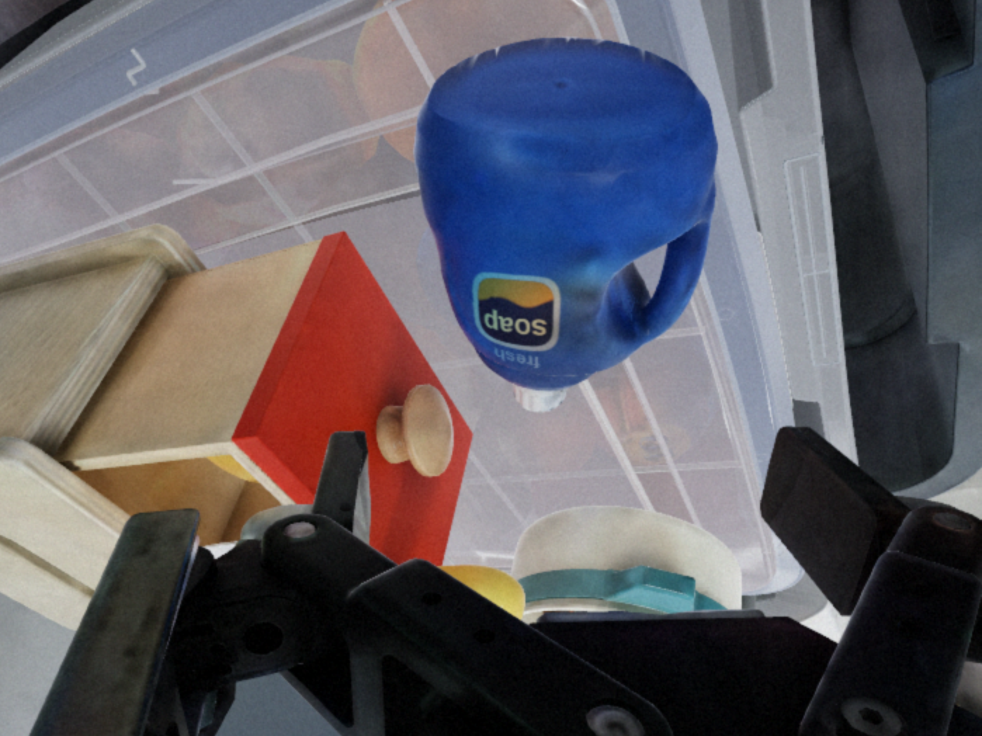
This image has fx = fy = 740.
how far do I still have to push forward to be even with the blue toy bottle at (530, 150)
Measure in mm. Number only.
22
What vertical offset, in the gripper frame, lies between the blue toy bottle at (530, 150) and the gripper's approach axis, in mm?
up: 60
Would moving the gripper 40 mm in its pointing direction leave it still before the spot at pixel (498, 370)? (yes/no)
yes
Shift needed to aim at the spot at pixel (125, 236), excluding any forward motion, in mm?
left: 143 and up: 23
